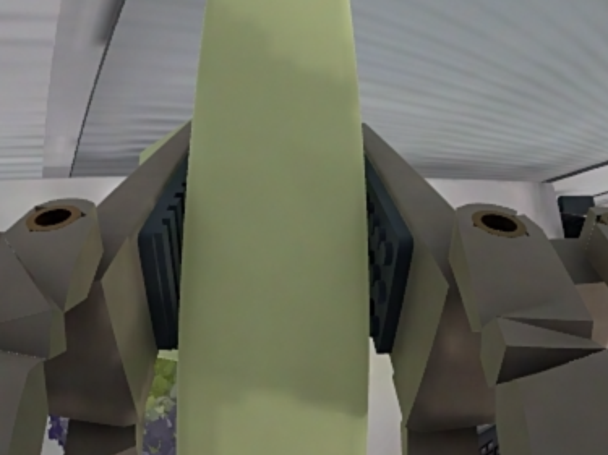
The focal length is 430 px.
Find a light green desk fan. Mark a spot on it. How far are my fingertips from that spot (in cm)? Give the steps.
Where the fingertips would meet: pixel (276, 165), depth: about 10.1 cm
Light green desk fan: pixel (258, 117), depth: about 6.5 cm
Ahead = object depth - fingertip depth = 6.5 - 10.1 = -3.6 cm
Right of the fingertips: about -0.4 cm
Down from the fingertips: about -0.3 cm
Total distance = sqrt(ahead^2 + right^2 + down^2) = sqrt((-3.6)^2 + (-0.4)^2 + (-0.3)^2) = 3.6 cm
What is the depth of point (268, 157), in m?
0.063
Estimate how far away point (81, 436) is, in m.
0.046
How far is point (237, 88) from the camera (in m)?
0.066
